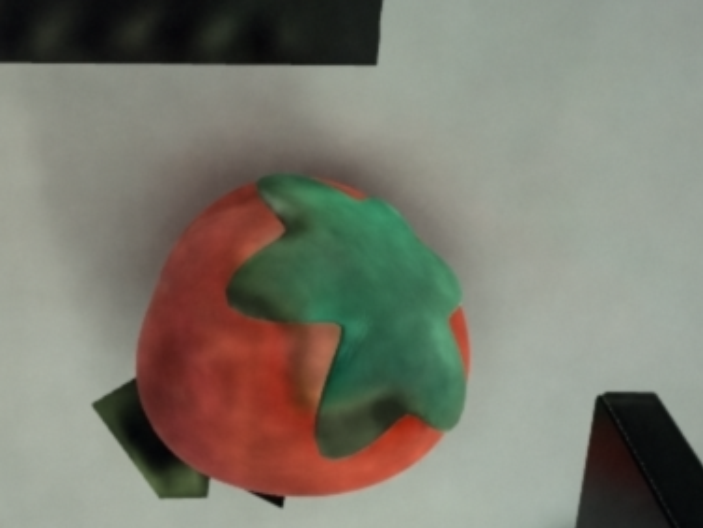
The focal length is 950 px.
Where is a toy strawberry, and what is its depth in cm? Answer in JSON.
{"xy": [304, 301], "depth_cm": 12.2}
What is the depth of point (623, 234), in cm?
17.0
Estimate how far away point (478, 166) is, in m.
0.161
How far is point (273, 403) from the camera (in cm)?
12.4
